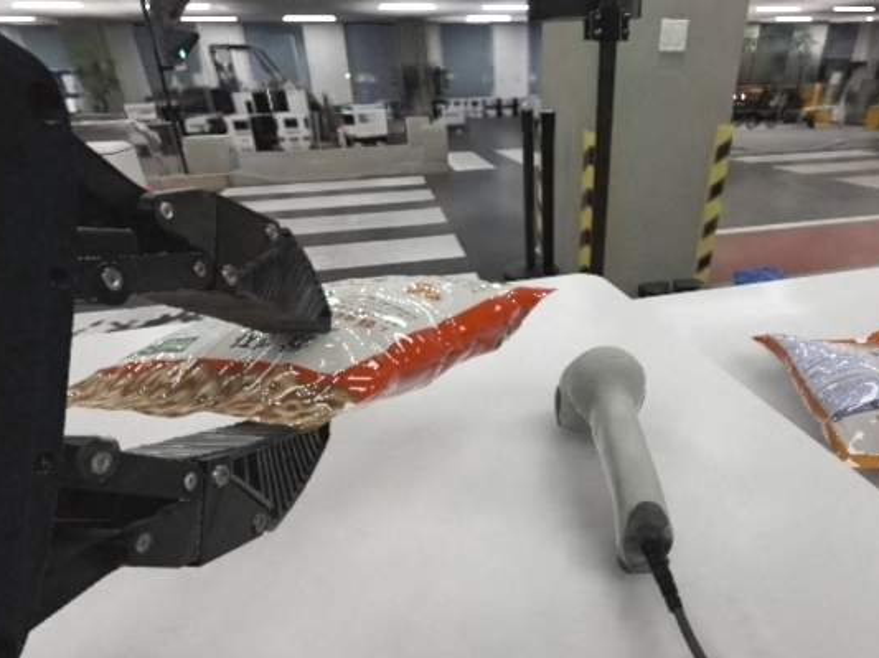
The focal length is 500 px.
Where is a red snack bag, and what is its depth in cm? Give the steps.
Location: (434, 335)
Edge pixels: (133, 410), (554, 288)
Apparent size = √((554 − 133)² + (410 − 288)²) = 438 px
Actual size ≈ 20.4 cm
Distance from the camera = focal length × actual size / apparent size = 500 × 20.4 / 438 = 23.3 cm
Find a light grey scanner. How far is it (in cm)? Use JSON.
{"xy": [645, 528], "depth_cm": 26.8}
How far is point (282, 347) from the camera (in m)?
0.182
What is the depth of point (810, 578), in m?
0.285
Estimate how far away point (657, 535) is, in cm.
27.0
